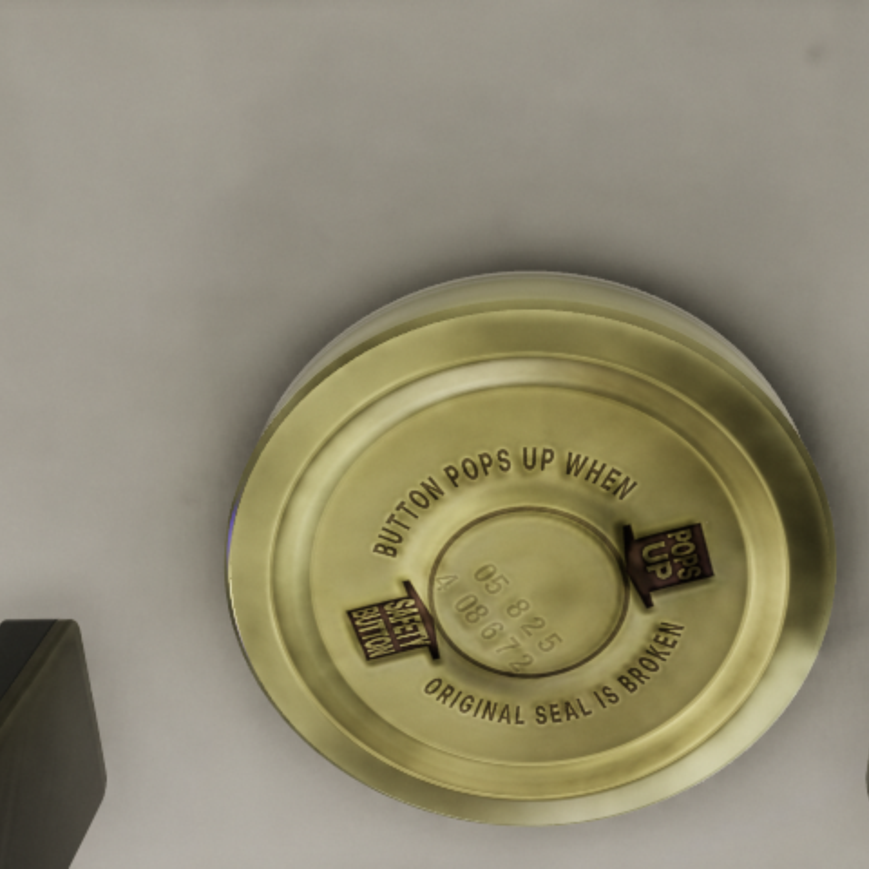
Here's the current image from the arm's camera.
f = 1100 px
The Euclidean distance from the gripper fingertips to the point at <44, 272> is 6 cm.
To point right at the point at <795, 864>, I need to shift 4 cm right and 4 cm down.
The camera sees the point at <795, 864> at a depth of 15 cm.
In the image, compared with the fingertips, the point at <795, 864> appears lower.
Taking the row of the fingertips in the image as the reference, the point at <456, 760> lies below it.
